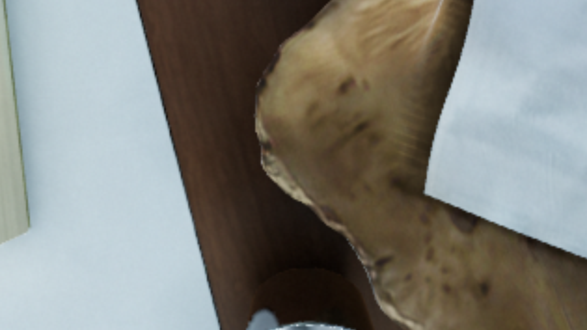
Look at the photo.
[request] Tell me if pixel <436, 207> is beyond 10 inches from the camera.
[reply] No
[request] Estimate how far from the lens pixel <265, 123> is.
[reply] Approx. 6.3 inches
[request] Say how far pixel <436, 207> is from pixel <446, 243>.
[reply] Approx. 0.5 inches
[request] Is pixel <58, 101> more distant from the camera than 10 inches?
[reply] No
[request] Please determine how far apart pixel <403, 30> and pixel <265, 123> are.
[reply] Approx. 2.3 inches
